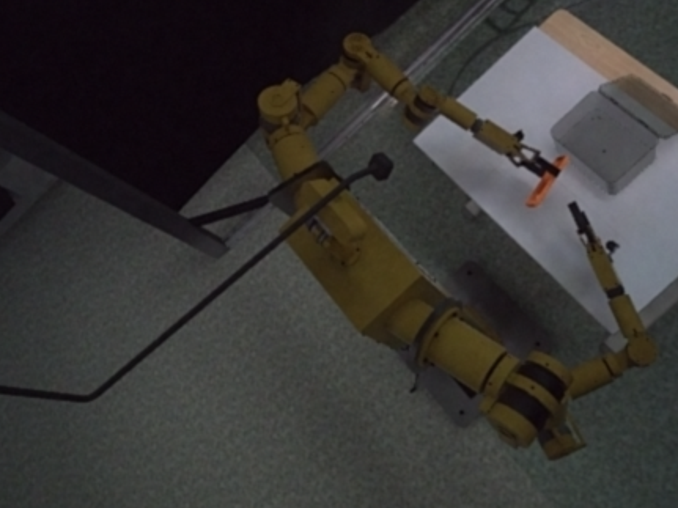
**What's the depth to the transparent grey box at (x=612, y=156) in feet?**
5.8 ft

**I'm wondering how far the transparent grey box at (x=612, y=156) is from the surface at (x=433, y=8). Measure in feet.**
4.6 ft

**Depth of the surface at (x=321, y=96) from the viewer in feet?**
5.7 ft

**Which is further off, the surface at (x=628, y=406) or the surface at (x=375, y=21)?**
the surface at (x=375, y=21)

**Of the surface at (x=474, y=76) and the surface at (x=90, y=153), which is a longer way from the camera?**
the surface at (x=474, y=76)

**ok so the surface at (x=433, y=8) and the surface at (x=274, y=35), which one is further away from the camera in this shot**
the surface at (x=433, y=8)

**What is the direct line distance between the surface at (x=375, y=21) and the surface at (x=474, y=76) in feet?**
1.6 ft

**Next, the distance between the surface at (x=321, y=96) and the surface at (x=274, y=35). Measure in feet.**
2.9 ft

